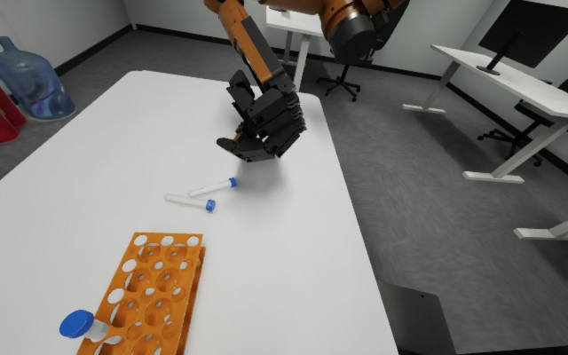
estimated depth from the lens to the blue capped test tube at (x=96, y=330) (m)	0.216
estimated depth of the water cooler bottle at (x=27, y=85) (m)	1.355
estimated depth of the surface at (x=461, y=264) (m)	1.289
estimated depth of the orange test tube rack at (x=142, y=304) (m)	0.253
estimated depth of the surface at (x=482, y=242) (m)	1.440
